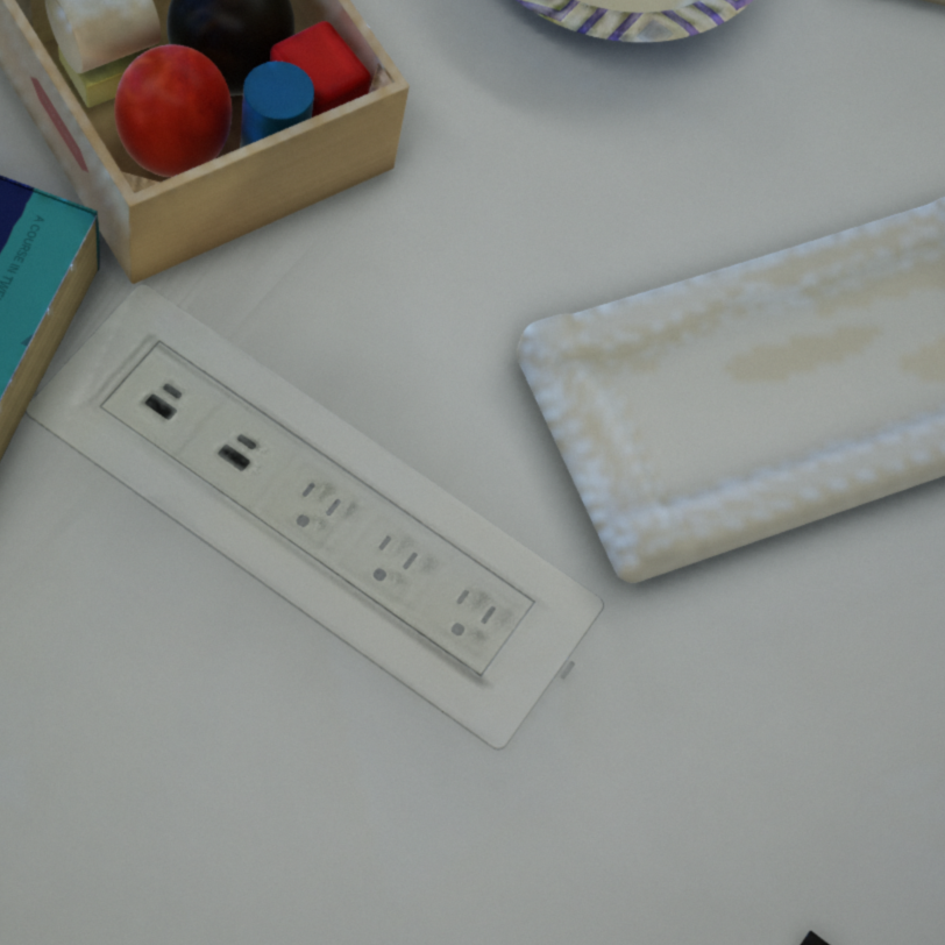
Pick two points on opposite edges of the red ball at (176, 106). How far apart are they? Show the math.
Physical size ≈ 5.0 cm
Edges: (117, 132), (226, 85)
Size in the image = √((226 - 117)² + (132 - 85)²) = 119 px
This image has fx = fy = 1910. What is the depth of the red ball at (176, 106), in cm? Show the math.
Distance = focal length × physical size / size in the image = 1910 × 5.0 / 119 = 80.3 cm
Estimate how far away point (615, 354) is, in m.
0.799
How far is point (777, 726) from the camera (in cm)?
75.9
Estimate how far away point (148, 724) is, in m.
0.732
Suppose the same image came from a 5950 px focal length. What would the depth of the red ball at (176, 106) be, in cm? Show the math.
Distance = focal length × physical size / size in the image = 5950 × 5.0 / 119 = 250.0 cm
